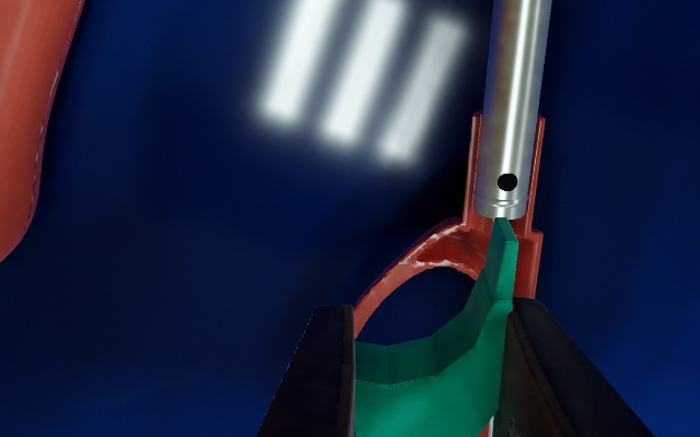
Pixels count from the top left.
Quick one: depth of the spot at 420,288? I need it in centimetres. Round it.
15 centimetres.
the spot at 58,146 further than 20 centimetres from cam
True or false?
False.
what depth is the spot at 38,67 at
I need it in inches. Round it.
5 inches.
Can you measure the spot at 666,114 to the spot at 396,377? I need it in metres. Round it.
0.07 metres.
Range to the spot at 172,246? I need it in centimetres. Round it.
14 centimetres.
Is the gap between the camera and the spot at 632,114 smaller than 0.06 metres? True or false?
False.
